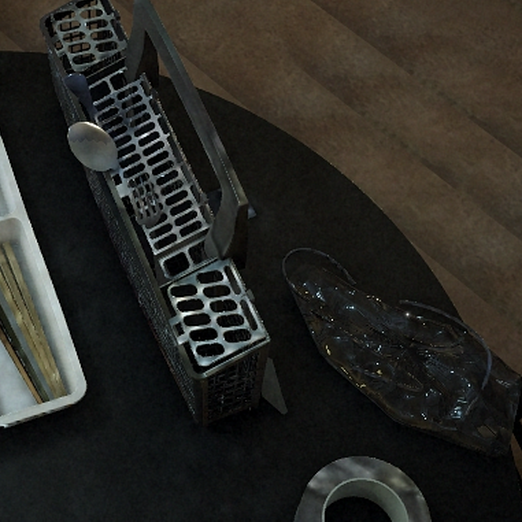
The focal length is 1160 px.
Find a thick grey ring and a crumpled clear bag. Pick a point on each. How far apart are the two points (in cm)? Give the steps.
Thick grey ring: at (395, 488), depth: about 106.8 cm
Crumpled clear bag: at (395, 350), depth: about 116.4 cm
Difference in the image plane: about 11.6 cm
Depth difference = 116.4 - 106.8 = 9.6 cm
Total distance = sqrt(difference in the image plane^2 + depth difference^2) = sqrt(11.6^2 + 9.6^2) = 15.1 cm
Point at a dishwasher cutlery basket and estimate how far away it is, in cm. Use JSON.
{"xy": [187, 304], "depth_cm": 113.4}
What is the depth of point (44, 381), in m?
1.16
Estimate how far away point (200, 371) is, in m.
1.16
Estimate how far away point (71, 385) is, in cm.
114.1
